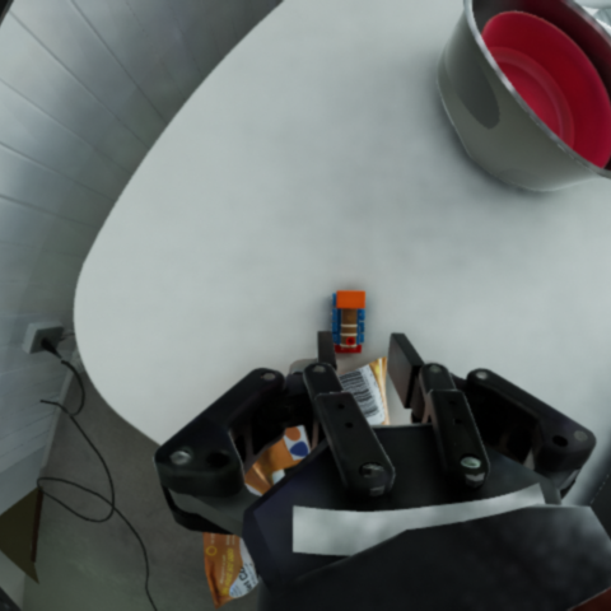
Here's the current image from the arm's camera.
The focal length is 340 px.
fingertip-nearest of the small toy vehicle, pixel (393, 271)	The small toy vehicle
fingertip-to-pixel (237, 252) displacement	2.6 in left / 1.7 in up / 1.5 in forward
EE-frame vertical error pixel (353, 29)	8.1 in up
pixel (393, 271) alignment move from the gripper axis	1.0 in right / 1.2 in up
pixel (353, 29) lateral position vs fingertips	0.3 in right
